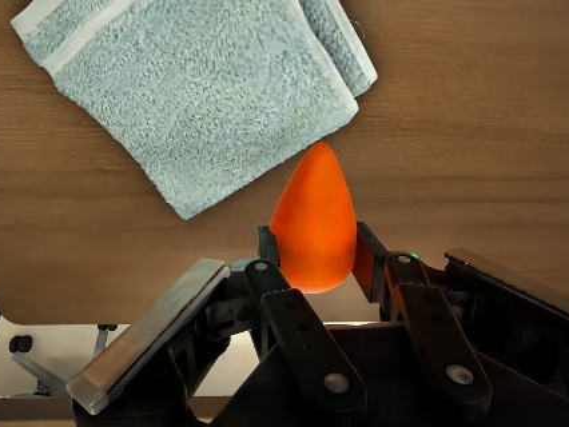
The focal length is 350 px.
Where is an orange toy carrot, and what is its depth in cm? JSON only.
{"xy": [321, 203], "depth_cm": 14.0}
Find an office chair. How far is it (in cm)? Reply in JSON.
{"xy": [59, 387], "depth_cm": 127.0}
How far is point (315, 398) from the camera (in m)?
0.07
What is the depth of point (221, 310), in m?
0.12
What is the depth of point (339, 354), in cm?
7.8
